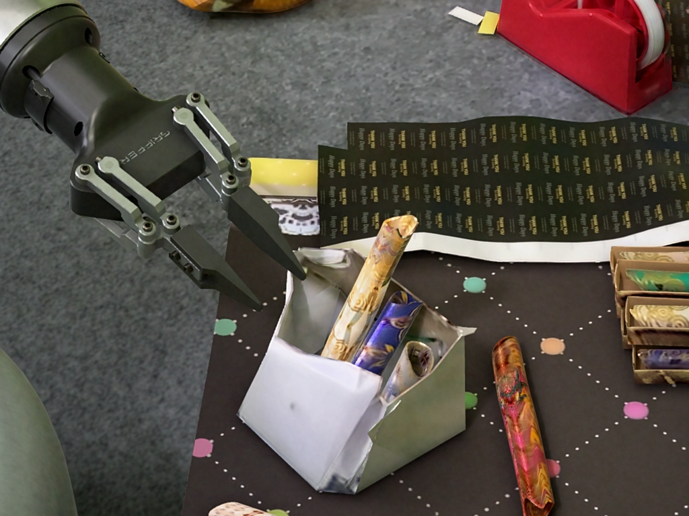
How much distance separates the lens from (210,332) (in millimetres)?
1638

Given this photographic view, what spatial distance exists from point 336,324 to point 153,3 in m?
0.821

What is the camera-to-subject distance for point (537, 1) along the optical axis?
185.9 cm

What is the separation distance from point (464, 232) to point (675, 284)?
14.3cm

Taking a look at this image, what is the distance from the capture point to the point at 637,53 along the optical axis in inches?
71.18

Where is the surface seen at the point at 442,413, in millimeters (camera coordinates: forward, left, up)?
(1181, -54, -86)

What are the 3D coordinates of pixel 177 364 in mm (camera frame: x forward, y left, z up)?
(1613, 125, -80)

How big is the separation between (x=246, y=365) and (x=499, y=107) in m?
0.639

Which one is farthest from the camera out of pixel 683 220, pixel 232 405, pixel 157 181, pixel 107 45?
pixel 107 45

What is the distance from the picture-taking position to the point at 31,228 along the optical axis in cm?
172.9

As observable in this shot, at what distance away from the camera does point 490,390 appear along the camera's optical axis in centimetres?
123.7

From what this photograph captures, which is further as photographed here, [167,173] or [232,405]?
[232,405]

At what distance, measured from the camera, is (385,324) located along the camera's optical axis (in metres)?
1.166

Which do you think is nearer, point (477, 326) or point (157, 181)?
point (157, 181)

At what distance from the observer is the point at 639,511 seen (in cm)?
116.9

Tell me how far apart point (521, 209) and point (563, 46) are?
532mm

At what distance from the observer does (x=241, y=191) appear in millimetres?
1143

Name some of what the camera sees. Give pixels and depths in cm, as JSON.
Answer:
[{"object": "long gold roll", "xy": [358, 310], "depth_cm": 117.1}, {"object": "purple roll", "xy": [383, 347], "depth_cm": 117.1}]
